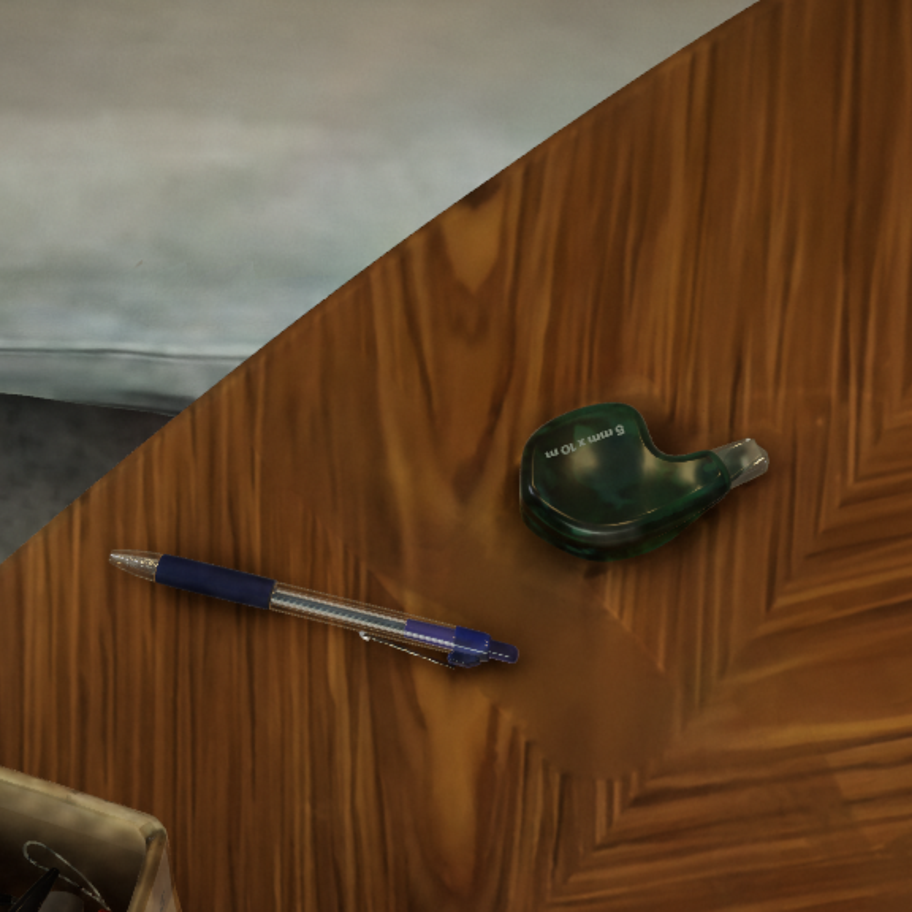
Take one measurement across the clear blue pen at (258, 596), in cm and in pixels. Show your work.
Real size ≈ 14.0 cm
Edge pixels: (109, 559), (514, 661)
Size in pixels = √((514 - 109)² + (661 - 559)²) = 418 px
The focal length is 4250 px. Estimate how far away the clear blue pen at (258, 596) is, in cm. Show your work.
Depth = focal length × real size / size in pixels = 4250 × 14.0 / 418 = 142.3 cm
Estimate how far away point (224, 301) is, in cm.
183.7
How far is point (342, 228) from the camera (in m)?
1.83
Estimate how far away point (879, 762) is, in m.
1.41
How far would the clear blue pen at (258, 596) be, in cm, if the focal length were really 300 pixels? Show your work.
Depth = focal length × real size / size in pixels = 300 × 14.0 / 418 = 10.0 cm
